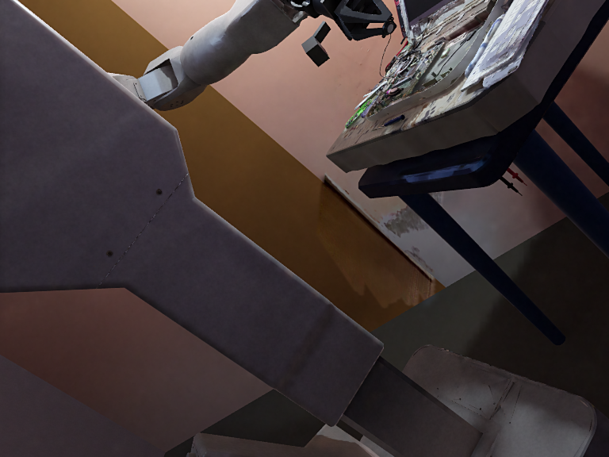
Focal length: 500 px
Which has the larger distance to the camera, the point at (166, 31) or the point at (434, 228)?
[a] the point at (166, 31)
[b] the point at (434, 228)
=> a
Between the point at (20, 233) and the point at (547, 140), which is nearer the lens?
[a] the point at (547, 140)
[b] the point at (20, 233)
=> b
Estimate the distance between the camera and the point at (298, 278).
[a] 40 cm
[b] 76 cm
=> b
